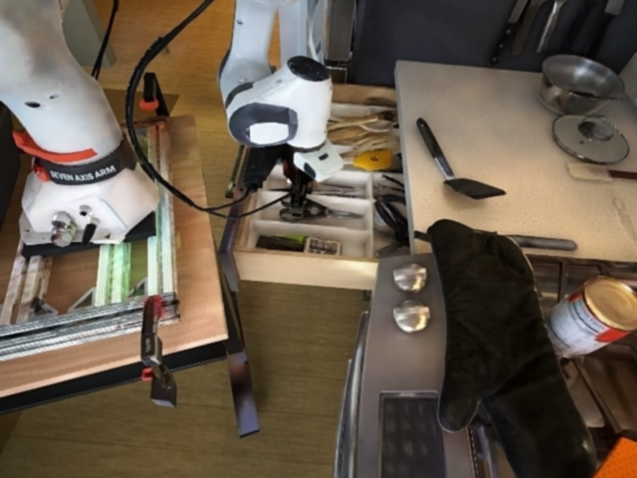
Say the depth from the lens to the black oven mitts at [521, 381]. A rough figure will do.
Roughly 46 centimeters from the viewpoint.

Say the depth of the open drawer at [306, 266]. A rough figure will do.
Roughly 76 centimeters from the viewpoint.

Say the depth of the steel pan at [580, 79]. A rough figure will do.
Roughly 98 centimeters from the viewpoint.

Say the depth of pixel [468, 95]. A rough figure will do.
Roughly 96 centimeters from the viewpoint.

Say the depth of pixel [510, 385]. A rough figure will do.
Roughly 46 centimeters from the viewpoint.

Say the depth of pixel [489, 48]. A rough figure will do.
Roughly 101 centimeters from the viewpoint.

